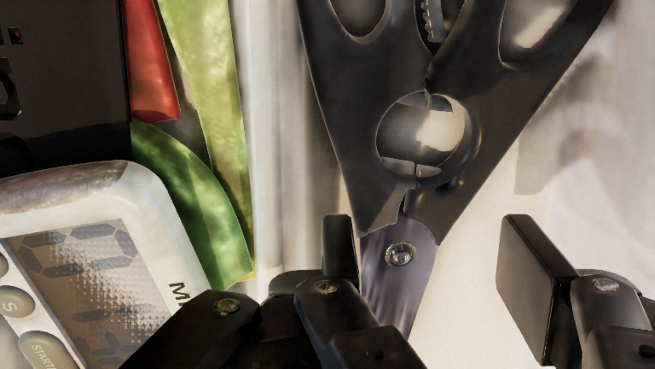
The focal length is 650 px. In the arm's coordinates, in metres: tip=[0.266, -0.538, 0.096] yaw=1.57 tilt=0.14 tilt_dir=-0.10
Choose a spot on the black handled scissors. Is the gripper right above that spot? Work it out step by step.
Black handled scissors: pixel (396, 272)
Where the gripper would land: (414, 220)
Error right in the picture ≈ -0.004 m
Error up in the picture ≈ -0.018 m
Picture right, in the arm's axes = (cos(yaw), sin(yaw)) = (cos(1.57), sin(1.57)) = (0.001, 1.000)
Picture up, in the arm's axes = (-sin(yaw), cos(yaw)) = (-1.000, 0.001)
Move = error right × picture right + error up × picture up = -0.004 × (0.001, 1.000) + (-0.018) × (-1.000, 0.001) = (0.018, -0.004) m
Goal = tip + move = (0.266, -0.538) + (0.018, -0.004) = (0.284, -0.542) m
Distance to move = √(0.018² + (-0.004)²) = 0.018 m
Lined up (within 0.02 m)? 0.018 < 0.02, so yes
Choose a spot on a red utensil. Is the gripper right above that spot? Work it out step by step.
Red utensil: pixel (143, 26)
Where the gripper would land: (414, 220)
Error right in the picture ≈ -0.071 m
Error up in the picture ≈ 0.054 m
Picture right, in the arm's axes = (cos(yaw), sin(yaw)) = (cos(1.57), sin(1.57)) = (0.001, 1.000)
Picture up, in the arm's axes = (-sin(yaw), cos(yaw)) = (-1.000, 0.001)
Move = error right × picture right + error up × picture up = -0.071 × (0.001, 1.000) + 0.054 × (-1.000, 0.001) = (-0.054, -0.071) m
Goal = tip + move = (0.266, -0.538) + (-0.054, -0.071) = (0.212, -0.609) m
Distance to move = √((-0.054)² + (-0.071)²) = 0.089 m
Lined up (within 0.02 m)? 0.089 ≥ 0.02, so no
